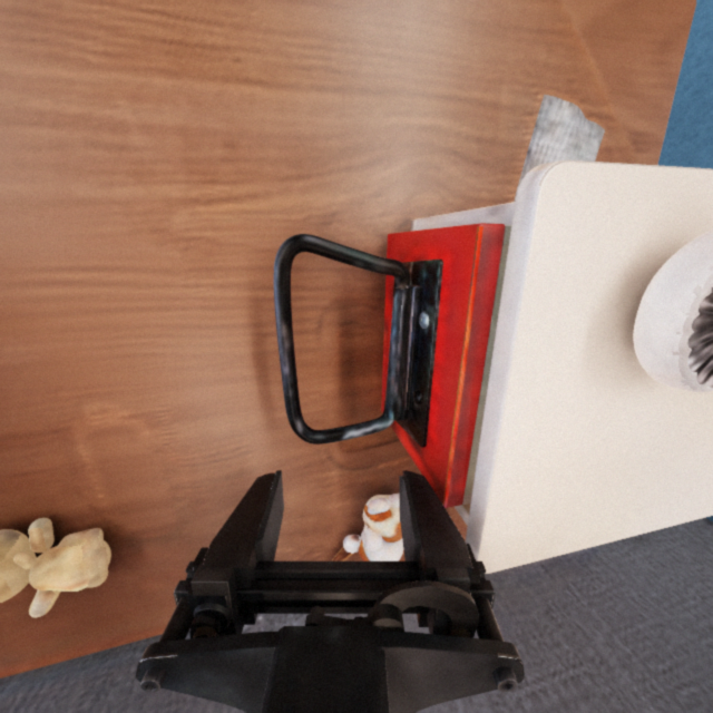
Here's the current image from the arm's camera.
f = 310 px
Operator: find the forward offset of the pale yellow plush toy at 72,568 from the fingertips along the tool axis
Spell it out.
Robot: eleven millimetres
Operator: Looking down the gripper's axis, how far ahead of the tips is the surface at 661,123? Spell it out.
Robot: one hundred thirteen millimetres
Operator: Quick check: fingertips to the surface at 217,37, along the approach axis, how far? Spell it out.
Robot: fifty-three millimetres
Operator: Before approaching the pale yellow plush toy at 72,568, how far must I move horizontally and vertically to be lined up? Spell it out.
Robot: one hundred fifty millimetres left and sixty-two millimetres down
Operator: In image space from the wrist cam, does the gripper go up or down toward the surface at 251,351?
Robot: up
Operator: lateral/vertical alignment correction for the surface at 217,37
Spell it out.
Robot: fifty-two millimetres left and one hundred ninety-two millimetres up
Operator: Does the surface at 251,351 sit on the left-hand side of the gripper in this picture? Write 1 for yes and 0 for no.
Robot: 1
